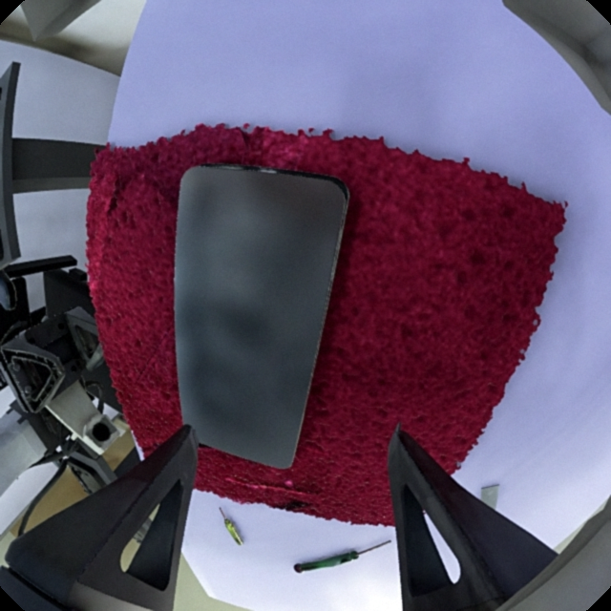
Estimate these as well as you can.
What's the range from the camera to the dark grey rounded slab at x=263, y=309? Use meters. Tell me briefly.

The dark grey rounded slab at x=263, y=309 lies at roughly 0.122 m from the camera.

Is pixel x=45, y=378 or is pixel x=504, y=280 the farther one from the camera? Tell me briefly.

Checking pixel x=45, y=378 against pixel x=504, y=280, the farther from the camera turns out to be pixel x=45, y=378.

Report the depth value at pixel x=317, y=231. Use meters. Tell me briefly.

The camera sees pixel x=317, y=231 at a depth of 0.107 m.

Quick one: pixel x=31, y=319 nearer the lens than pixel x=333, y=341? True or false?

false

